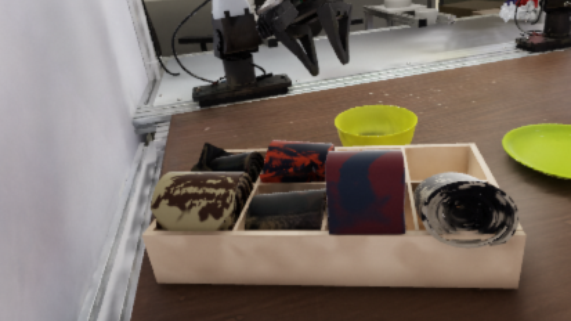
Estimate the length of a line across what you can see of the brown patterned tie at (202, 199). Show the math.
True size ≈ 5.3 cm
Endpoints: (202, 171), (202, 231)
Apparent size = 231 - 171 = 60 px
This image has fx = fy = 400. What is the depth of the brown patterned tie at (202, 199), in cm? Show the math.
Depth = focal length × true size / apparent size = 400 × 5.3 / 60 = 35.3 cm
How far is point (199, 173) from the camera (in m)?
0.357
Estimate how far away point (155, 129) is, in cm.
76.9
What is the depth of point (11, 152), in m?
0.334
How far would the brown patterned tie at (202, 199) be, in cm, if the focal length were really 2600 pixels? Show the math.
Depth = focal length × true size / apparent size = 2600 × 5.3 / 60 = 229.7 cm
